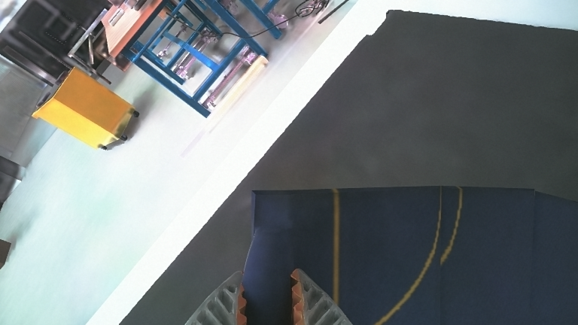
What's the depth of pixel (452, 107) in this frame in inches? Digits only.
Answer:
23
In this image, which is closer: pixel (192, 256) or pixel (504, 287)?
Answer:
pixel (504, 287)
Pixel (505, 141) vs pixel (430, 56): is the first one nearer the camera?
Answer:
Yes.
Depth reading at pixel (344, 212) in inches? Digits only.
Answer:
5
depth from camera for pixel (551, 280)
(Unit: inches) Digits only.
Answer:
9
